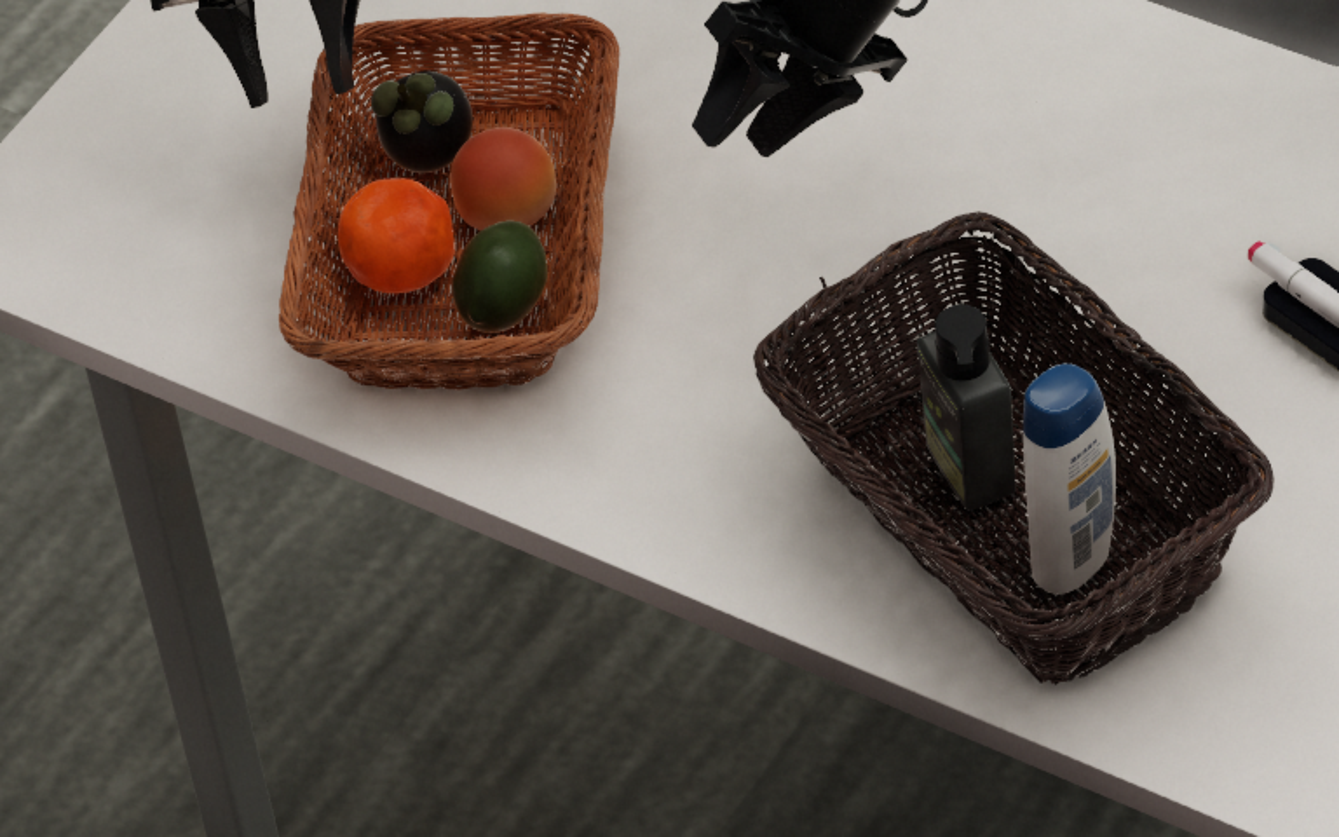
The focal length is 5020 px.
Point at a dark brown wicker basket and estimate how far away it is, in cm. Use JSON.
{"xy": [1059, 646], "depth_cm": 291.1}
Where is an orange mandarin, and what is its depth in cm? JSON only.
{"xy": [384, 244], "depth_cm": 315.0}
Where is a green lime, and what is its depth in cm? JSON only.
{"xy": [497, 278], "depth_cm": 310.9}
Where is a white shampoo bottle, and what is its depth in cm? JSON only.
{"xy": [1057, 522], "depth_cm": 294.1}
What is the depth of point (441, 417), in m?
3.146
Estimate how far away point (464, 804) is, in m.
3.885
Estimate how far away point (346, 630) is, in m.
4.010
